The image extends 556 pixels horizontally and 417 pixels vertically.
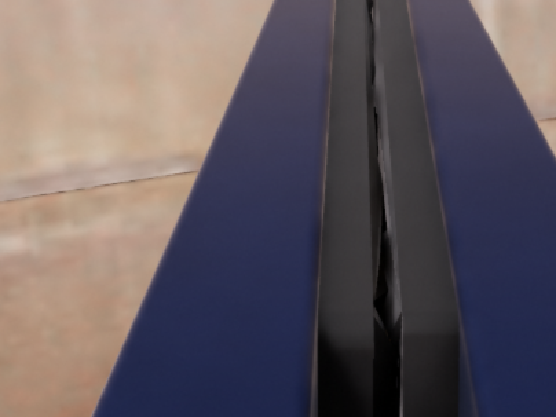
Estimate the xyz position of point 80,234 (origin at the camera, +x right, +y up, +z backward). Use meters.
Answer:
(-0.027, -0.004, -0.154)

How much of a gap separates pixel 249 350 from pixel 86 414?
0.133 metres

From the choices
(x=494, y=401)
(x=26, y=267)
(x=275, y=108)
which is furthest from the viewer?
(x=26, y=267)

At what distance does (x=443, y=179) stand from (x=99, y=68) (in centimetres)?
10.3

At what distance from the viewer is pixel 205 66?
148mm

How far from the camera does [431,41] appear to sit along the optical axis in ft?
0.215

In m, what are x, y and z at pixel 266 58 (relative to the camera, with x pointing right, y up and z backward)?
(-0.001, 0.008, -0.063)

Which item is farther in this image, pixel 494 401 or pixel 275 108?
pixel 275 108

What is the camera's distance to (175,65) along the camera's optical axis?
0.483 feet

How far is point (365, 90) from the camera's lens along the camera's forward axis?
61 millimetres

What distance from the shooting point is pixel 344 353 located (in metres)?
0.039

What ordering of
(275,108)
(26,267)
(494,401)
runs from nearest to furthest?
(494,401)
(275,108)
(26,267)

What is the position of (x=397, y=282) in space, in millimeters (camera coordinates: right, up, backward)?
(5, -3, -43)

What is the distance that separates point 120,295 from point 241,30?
0.134 feet

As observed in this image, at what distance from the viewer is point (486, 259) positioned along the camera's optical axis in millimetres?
41

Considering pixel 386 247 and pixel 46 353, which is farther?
pixel 46 353

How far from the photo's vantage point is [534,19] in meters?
0.158

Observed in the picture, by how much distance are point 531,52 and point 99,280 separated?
0.069 m

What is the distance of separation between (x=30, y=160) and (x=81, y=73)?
0.044ft

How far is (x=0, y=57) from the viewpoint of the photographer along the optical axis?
0.142m

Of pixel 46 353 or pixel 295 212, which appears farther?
pixel 46 353

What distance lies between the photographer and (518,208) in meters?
0.045
